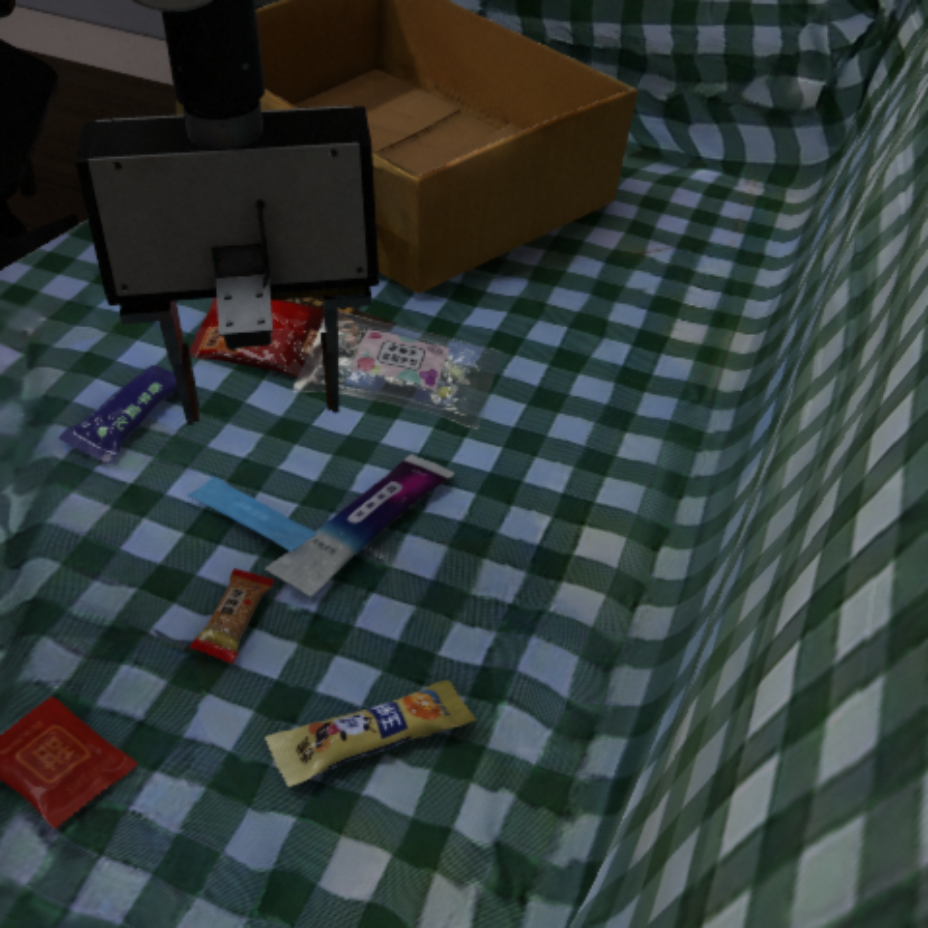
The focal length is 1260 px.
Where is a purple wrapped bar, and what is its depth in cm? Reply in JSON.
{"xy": [113, 416], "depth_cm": 89.0}
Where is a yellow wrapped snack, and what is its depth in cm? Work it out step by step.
Pixel: (435, 712)
Edge pixels: (274, 762), (459, 696)
Span in the image = √((459 - 274)² + (762 - 696)²) = 196 px
True span ≈ 11.3 cm
Depth = focal length · true span / span in the image = 1260 · 11.3 / 196 = 72.6 cm
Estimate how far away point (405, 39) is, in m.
1.297
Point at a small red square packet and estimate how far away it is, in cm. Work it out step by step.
Pixel: (55, 770)
Edge pixels: (25, 796), (82, 723)
Span in the image = √((82 - 25)² + (796 - 723)²) = 93 px
True span ≈ 5.1 cm
Depth = focal length · true span / span in the image = 1260 · 5.1 / 93 = 69.1 cm
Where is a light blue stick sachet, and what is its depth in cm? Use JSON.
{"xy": [294, 536], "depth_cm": 82.1}
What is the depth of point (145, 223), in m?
0.627
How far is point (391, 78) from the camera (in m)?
1.326
